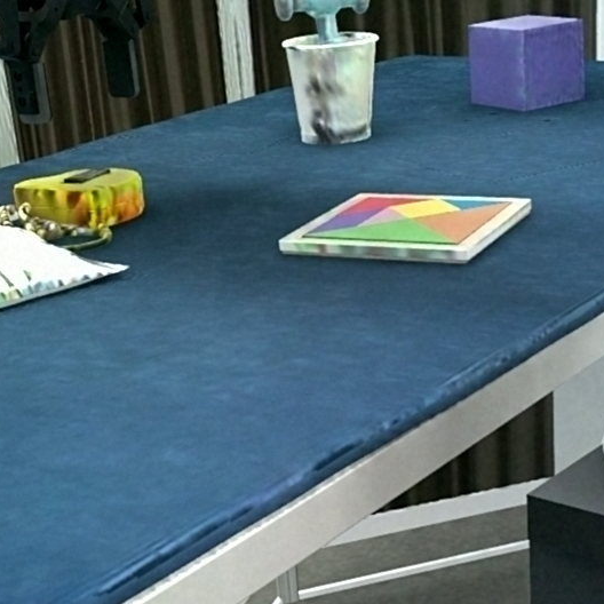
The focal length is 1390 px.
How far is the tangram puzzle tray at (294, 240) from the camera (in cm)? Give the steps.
Actual span ≈ 12.5 cm
Edges: (305, 224), (505, 231)
Span in pixels = √((505 − 305)² + (231 − 224)²) = 200 px
Depth = focal length × actual span / span in pixels = 1390 × 12.5 / 200 = 86.9 cm
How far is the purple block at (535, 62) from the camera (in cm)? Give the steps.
Actual span ≈ 9.9 cm
Edges: (470, 64), (583, 61)
Span in pixels = √((583 − 470)² + (64 − 61)²) = 113 px
Depth = focal length × actual span / span in pixels = 1390 × 9.9 / 113 = 121.8 cm
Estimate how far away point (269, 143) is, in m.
1.157
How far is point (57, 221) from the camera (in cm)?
93.7
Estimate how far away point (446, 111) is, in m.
1.232
